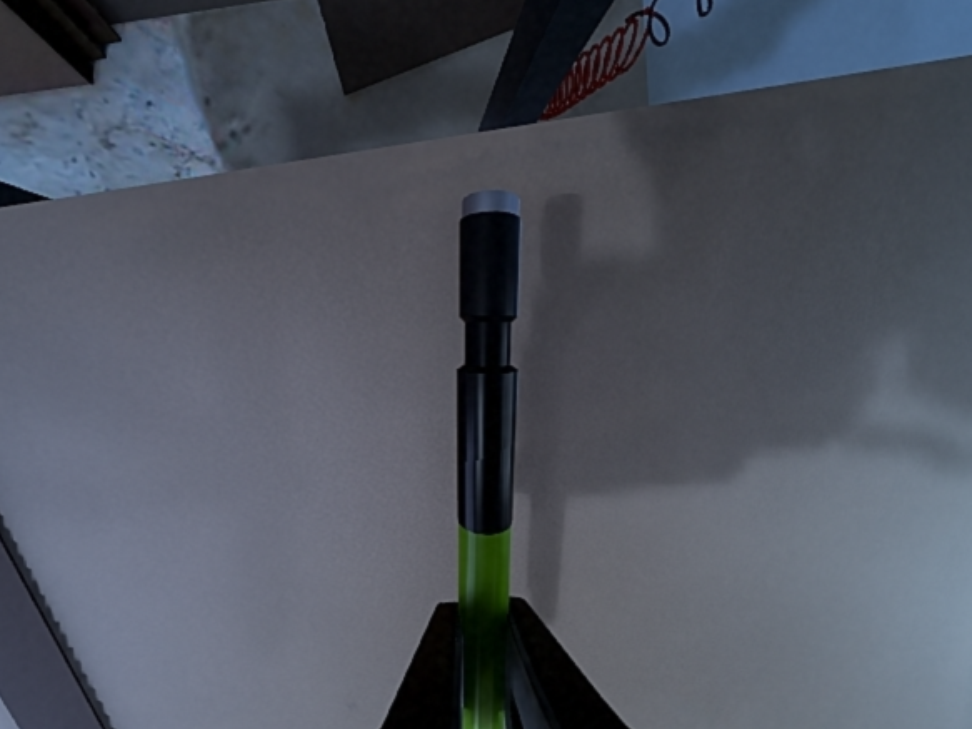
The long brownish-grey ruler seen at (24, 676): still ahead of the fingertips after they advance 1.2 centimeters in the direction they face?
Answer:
Yes
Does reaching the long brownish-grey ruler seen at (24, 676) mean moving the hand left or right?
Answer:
left
